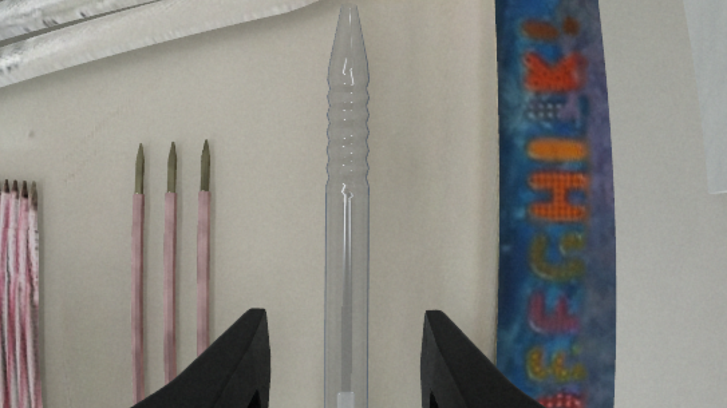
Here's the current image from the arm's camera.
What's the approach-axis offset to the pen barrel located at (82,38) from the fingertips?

Counting only the direction the gripper points, the pen barrel located at (82,38) is ahead of the jaw tips by 0.052m.

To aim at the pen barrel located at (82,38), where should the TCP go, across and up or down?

Lining up the fingers on the pen barrel located at (82,38) means moving them 0.063m to the left and 0.042m up.

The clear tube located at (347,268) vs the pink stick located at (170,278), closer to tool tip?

Comparing the clear tube located at (347,268) with the pink stick located at (170,278), the fingertips are nearer to the clear tube.

